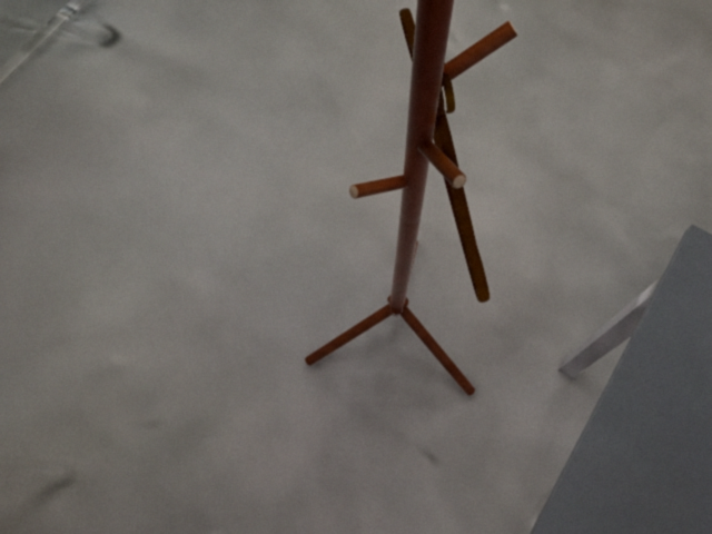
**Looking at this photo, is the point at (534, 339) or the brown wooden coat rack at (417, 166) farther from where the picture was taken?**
the point at (534, 339)

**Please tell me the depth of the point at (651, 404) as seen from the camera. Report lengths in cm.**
92cm

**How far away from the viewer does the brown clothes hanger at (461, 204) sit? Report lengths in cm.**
82cm

